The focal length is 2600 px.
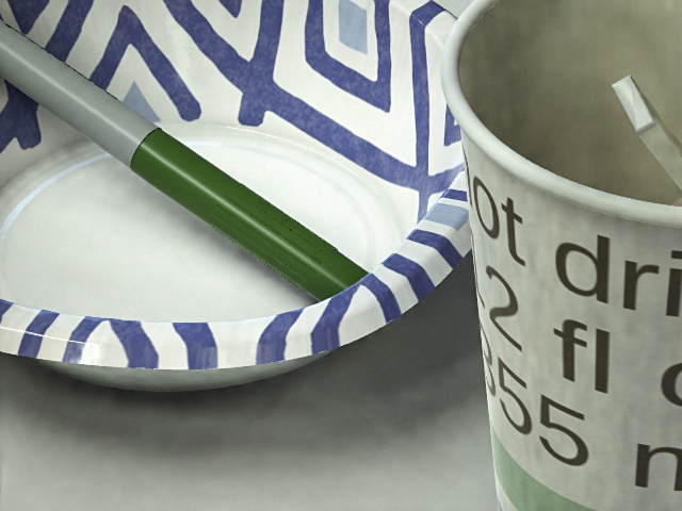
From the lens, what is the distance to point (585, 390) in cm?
44.7

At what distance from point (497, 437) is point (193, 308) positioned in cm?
11.3

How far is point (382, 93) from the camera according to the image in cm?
61.1

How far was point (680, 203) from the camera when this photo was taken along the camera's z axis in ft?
1.564

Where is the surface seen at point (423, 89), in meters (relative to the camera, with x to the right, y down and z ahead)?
(0.019, -0.038, 0.598)

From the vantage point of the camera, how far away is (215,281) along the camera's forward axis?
582 millimetres

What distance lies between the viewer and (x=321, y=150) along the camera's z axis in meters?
0.623

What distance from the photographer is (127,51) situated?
0.627 metres

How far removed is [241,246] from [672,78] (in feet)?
0.404

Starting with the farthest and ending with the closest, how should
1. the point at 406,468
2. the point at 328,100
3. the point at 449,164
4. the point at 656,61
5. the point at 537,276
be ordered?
1. the point at 328,100
2. the point at 449,164
3. the point at 406,468
4. the point at 656,61
5. the point at 537,276

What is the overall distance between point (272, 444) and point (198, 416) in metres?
0.018

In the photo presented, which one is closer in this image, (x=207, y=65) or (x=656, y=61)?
(x=656, y=61)

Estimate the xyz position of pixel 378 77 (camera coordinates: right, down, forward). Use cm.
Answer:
(0.9, -4.2, 61.1)

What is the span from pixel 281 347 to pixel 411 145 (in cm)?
10.1

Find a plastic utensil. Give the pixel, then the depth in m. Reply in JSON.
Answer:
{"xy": [665, 152], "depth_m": 0.374}

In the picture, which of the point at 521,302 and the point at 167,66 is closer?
the point at 521,302

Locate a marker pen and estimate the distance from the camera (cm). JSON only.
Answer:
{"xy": [53, 92], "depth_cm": 58.5}

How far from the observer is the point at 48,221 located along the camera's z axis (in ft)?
1.970

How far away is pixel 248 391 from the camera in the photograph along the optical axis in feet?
1.822
